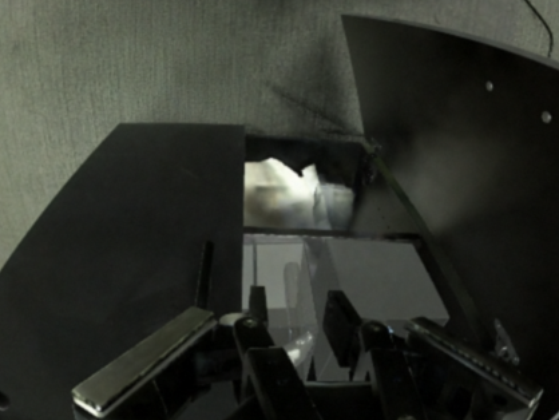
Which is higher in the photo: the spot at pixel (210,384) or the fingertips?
In the photo, the fingertips appear higher than the spot at pixel (210,384).
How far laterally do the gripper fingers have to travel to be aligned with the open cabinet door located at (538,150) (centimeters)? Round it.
Something like 19 centimetres to the right.
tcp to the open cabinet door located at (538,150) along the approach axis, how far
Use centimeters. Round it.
4 centimetres from the fingertips.
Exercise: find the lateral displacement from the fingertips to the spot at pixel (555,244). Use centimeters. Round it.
21 centimetres to the right, more or less.
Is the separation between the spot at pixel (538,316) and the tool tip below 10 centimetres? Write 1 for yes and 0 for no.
0
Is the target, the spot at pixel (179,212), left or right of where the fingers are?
From what I can see, left.
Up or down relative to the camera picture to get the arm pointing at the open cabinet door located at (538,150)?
Up.
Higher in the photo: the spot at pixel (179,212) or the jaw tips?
The spot at pixel (179,212) is higher in the photo.
